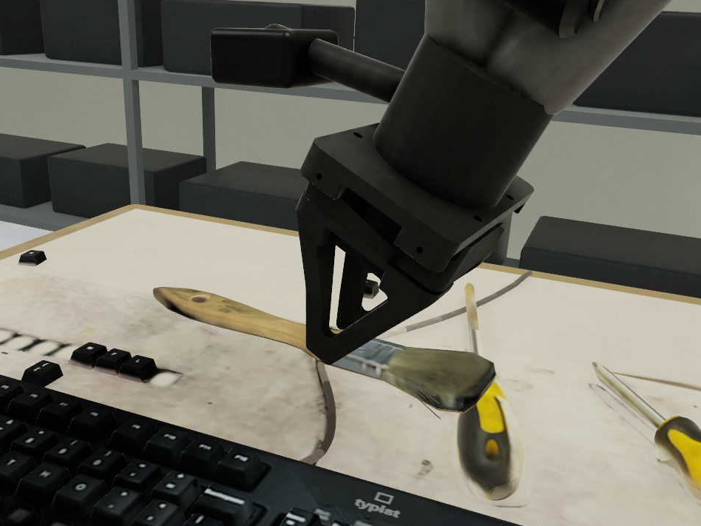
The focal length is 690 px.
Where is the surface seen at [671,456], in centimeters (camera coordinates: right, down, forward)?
(16.0, 9.6, 34.6)

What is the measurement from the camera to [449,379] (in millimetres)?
291

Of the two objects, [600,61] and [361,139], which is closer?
[600,61]

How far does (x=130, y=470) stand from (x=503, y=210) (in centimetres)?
19.3

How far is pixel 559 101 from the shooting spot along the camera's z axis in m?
0.239

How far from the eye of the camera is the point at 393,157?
25.8 cm

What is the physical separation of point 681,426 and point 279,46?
0.265 metres

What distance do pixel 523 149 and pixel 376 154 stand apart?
0.054 metres

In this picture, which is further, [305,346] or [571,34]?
[305,346]

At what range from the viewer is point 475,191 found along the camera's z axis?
25.5 cm

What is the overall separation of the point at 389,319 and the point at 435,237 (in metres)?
0.056

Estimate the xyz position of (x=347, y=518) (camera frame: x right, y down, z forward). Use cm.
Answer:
(-0.1, 10.7, 28.9)

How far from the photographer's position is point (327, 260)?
292 mm

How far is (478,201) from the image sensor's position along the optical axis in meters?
0.259

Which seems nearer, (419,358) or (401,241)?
(401,241)

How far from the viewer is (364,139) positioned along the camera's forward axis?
0.882 ft

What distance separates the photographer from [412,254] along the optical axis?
23.7 centimetres
